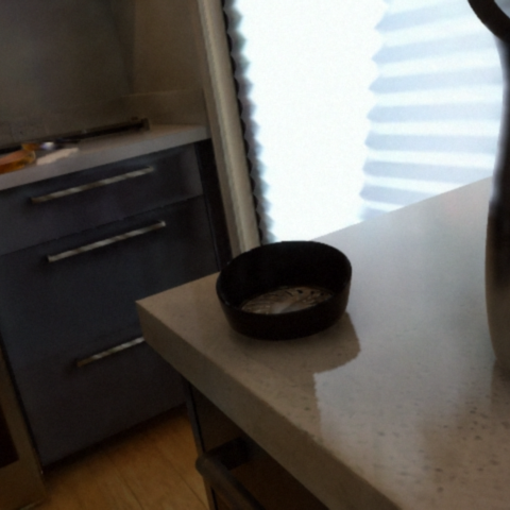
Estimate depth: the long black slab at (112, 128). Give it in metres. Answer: 1.87
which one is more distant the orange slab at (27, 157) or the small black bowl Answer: orange slab
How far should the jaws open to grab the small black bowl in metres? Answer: 0.09
